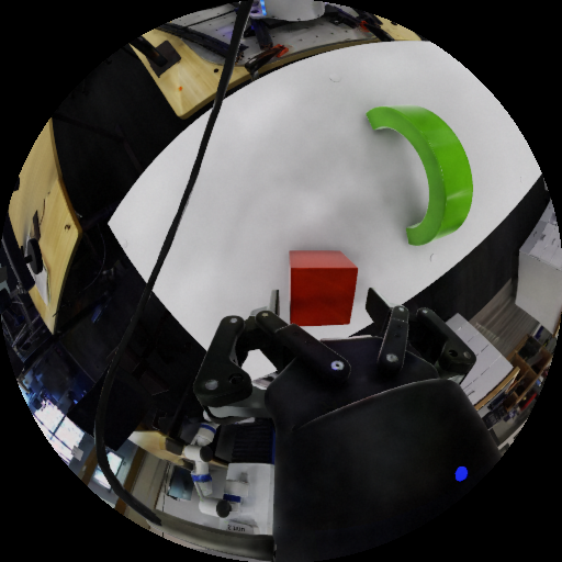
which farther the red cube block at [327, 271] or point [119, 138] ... Point [119, 138]
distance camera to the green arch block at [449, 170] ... 8.3 centimeters
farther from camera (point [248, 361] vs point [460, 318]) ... Point [460, 318]
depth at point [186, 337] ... 138.9 centimeters
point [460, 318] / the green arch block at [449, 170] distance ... 169.0 centimeters
